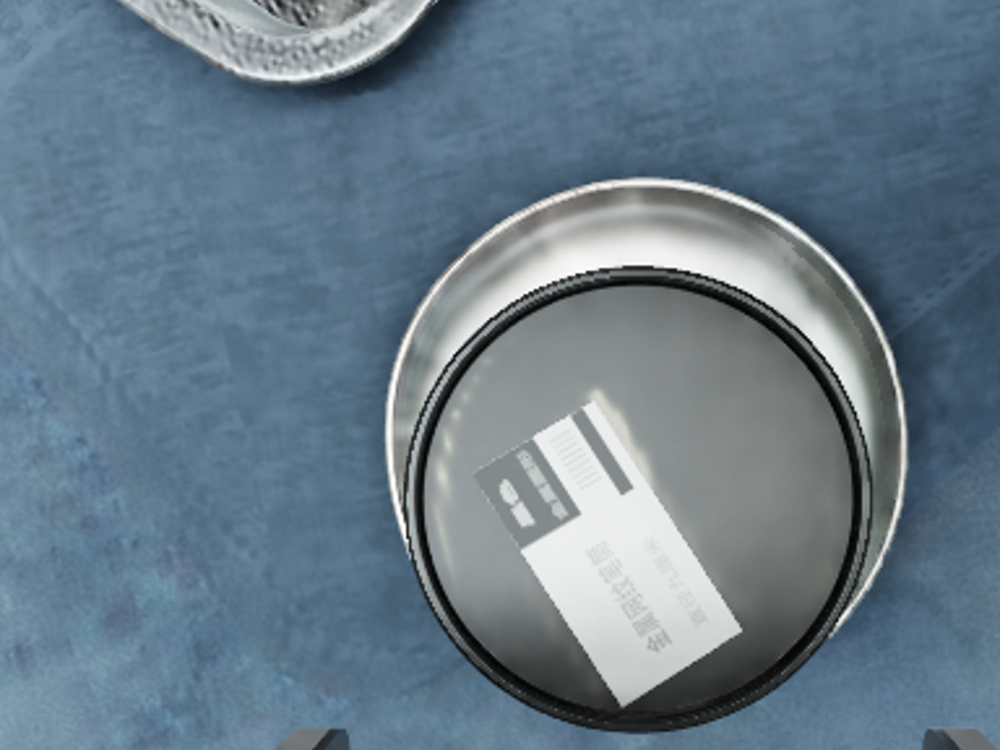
### Width of the black mesh pen cup greater than 2 inches? True or false?
True.

